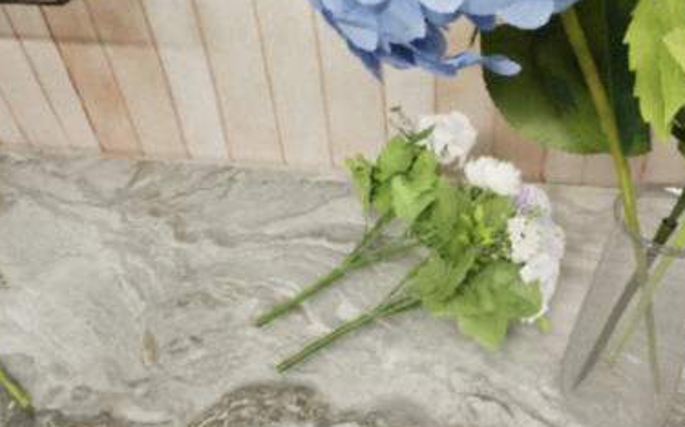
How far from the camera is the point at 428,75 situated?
0.649 m

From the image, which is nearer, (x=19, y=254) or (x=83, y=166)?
(x=19, y=254)

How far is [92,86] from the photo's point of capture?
798 millimetres

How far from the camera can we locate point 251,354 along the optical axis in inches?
20.78

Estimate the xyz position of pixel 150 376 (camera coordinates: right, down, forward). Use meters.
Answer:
(-0.166, 0.144, 0.526)

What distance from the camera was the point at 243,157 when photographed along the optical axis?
0.801 m

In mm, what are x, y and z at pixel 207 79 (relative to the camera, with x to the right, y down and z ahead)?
(-168, -172, 740)

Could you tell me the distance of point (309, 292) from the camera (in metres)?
0.564

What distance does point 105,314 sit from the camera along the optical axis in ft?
1.939

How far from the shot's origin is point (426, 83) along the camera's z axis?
0.655 meters

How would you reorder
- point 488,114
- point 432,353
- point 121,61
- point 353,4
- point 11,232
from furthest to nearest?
point 121,61 → point 11,232 → point 488,114 → point 432,353 → point 353,4

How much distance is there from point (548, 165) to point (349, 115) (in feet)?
0.853

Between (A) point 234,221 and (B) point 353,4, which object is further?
(A) point 234,221

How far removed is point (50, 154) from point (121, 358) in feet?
1.359

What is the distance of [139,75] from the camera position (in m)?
0.765

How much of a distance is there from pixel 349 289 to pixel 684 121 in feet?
1.175

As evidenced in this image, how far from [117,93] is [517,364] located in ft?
2.044
